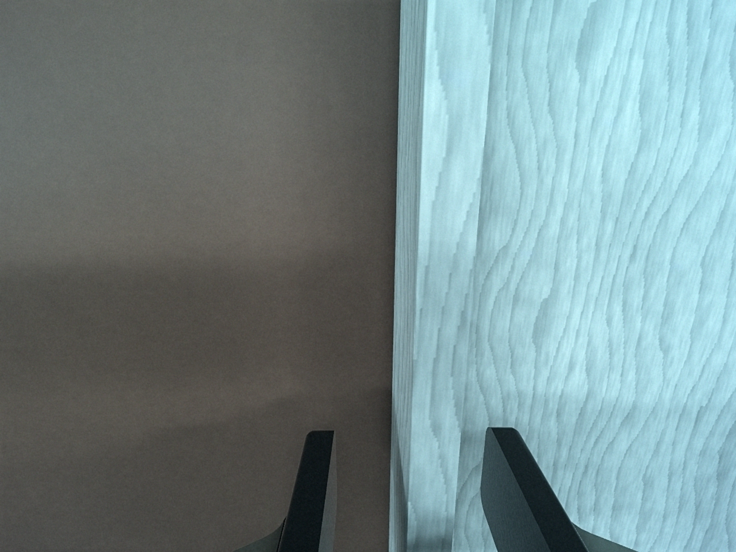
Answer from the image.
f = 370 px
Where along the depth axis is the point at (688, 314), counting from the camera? 9.5 cm.
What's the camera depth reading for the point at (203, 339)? 10.2 cm.
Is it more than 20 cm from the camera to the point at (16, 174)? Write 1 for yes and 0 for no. 0
